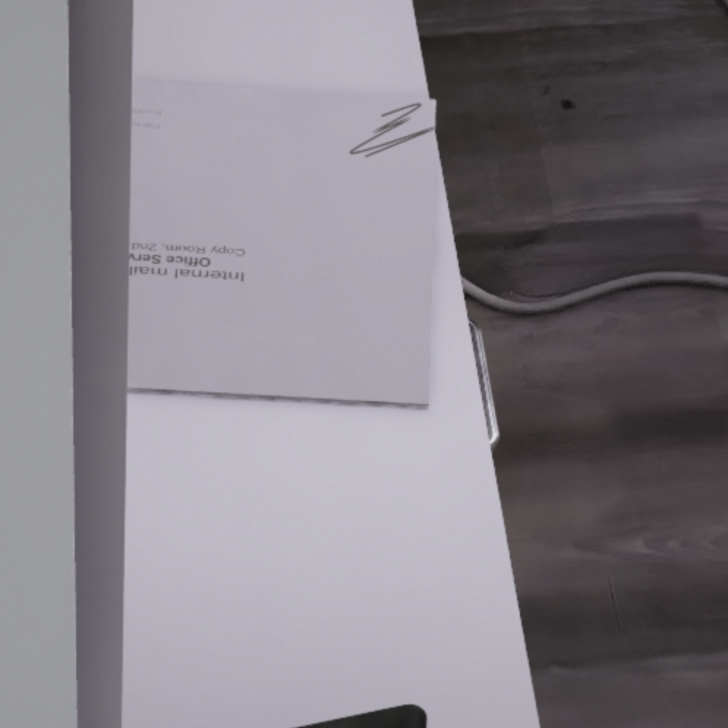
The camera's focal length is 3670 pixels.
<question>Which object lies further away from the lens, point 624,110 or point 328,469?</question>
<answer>point 624,110</answer>
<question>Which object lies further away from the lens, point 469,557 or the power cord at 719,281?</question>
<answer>the power cord at 719,281</answer>
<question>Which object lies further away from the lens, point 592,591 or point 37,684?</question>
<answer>point 592,591</answer>
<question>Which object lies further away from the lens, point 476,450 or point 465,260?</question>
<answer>point 465,260</answer>
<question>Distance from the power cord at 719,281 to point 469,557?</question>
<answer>1.23 meters</answer>
